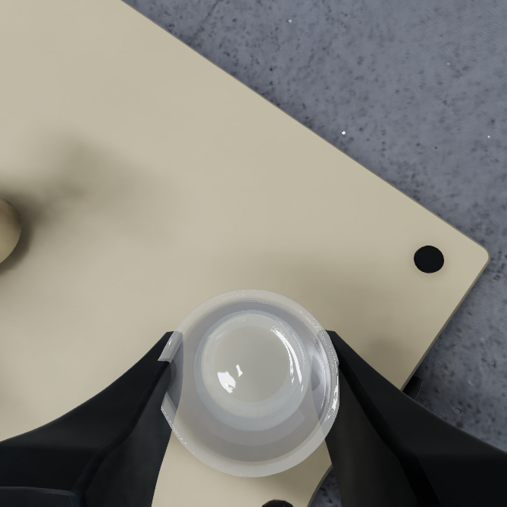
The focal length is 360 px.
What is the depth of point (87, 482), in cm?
5.4
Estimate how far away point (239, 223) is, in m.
0.189
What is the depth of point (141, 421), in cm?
7.7
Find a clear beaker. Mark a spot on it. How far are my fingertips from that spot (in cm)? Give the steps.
Where the fingertips would meet: pixel (250, 350), depth: about 12.7 cm
Clear beaker: pixel (273, 355), depth: about 13.3 cm
Forward = object depth - fingertip depth = 13.3 - 12.7 = 0.6 cm
Right of the fingertips: about 0.9 cm
Down from the fingertips: about 0.3 cm
Straight-line distance = sqrt(forward^2 + right^2 + down^2) = sqrt(0.6^2 + 0.9^2 + 0.3^2) = 1.1 cm
